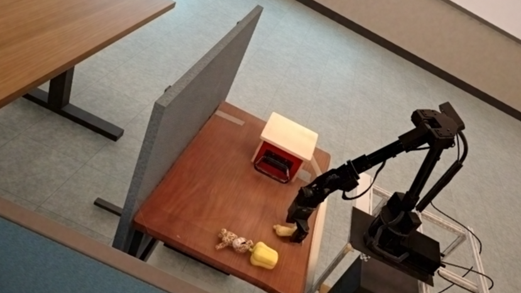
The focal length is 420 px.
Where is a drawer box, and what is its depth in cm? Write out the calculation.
Location: (283, 132)
Edges: (260, 135), (310, 160)
Span in the image = sqrt((310 - 260)**2 + (160 - 135)**2) = 56 px
Real span ~ 15.1 cm
Depth = focal length * real span / span in the image = 420 * 15.1 / 56 = 113.2 cm
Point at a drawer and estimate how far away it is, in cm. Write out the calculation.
Location: (266, 157)
Edges: (257, 154), (294, 173)
Span in the image = sqrt((294 - 257)**2 + (173 - 154)**2) = 42 px
Real span ~ 11.6 cm
Depth = focal length * real span / span in the image = 420 * 11.6 / 42 = 116.0 cm
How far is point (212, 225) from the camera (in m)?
0.962
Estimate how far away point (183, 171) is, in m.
1.051
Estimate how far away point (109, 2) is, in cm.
151.1
